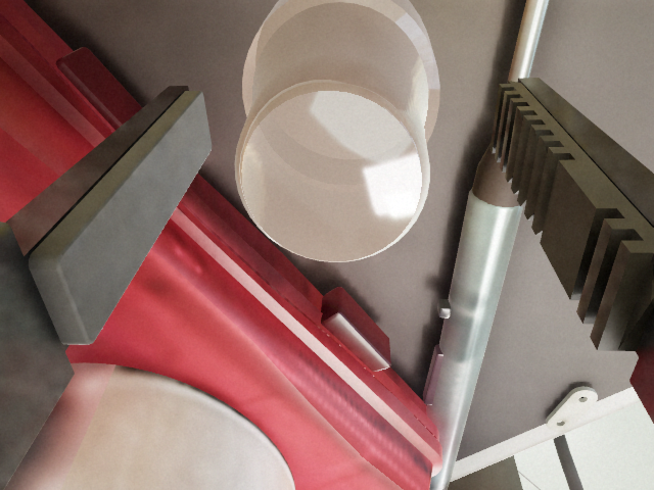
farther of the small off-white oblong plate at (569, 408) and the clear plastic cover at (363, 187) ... The small off-white oblong plate.
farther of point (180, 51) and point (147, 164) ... Point (180, 51).
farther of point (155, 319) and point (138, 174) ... Point (155, 319).
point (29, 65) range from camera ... 0.11 metres.
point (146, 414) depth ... 0.13 metres.
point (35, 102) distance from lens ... 0.11 metres.
